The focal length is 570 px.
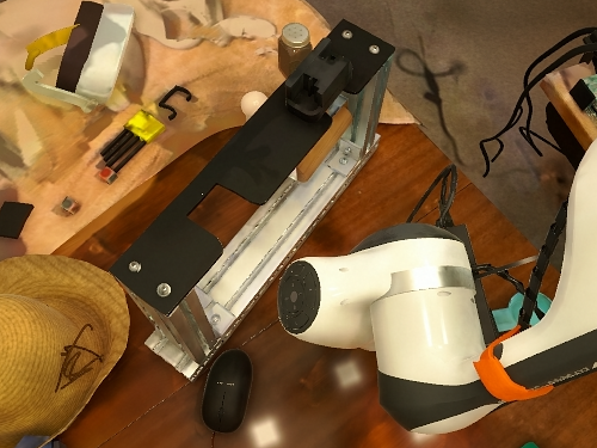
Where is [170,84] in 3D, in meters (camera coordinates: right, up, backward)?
(-0.225, 0.246, -1.007)

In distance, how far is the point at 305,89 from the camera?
0.663m

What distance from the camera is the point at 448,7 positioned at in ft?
7.001

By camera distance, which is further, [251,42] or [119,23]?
[251,42]

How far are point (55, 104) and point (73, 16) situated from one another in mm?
203

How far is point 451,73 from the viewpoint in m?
2.000

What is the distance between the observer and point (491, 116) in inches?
75.71

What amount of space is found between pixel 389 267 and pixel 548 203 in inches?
57.87

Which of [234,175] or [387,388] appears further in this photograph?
[234,175]

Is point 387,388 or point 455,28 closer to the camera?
point 387,388

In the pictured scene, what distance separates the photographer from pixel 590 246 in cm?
34.8

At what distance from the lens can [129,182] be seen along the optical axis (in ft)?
3.023

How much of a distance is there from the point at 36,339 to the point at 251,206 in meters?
0.363

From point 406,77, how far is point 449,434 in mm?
1470

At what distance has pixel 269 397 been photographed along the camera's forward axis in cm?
78.4

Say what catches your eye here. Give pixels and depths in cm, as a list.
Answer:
- black computer mouse [222, 392]: 75.4 cm
- headset [103, 43]: 92.8 cm
- black rods [148, 128]: 95.3 cm
- straw hat [45, 331]: 70.7 cm

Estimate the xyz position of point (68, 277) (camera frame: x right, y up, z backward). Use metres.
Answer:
(-0.322, -0.075, -0.811)

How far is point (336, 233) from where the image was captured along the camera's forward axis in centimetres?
89.0
